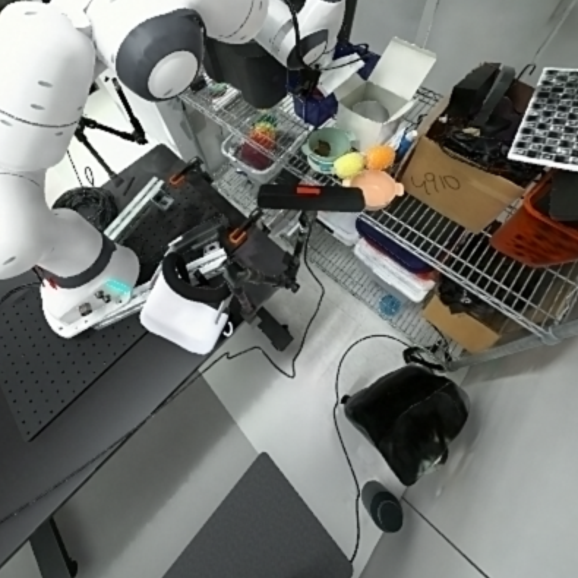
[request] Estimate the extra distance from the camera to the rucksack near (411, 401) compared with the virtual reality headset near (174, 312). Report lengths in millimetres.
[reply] Approximately 512 millimeters
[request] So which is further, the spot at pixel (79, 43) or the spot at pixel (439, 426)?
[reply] The spot at pixel (439, 426)
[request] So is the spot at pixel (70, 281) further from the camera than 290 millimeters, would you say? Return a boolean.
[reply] True
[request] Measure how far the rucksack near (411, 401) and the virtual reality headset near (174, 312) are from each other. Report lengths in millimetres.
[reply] Approximately 810 millimeters
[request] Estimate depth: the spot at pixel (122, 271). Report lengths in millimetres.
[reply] Approximately 711 millimeters
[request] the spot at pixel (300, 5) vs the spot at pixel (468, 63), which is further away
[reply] The spot at pixel (468, 63)
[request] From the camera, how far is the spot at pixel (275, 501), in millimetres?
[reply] Approximately 1420 millimeters
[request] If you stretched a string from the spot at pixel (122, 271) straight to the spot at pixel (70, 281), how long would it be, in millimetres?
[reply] Approximately 104 millimeters
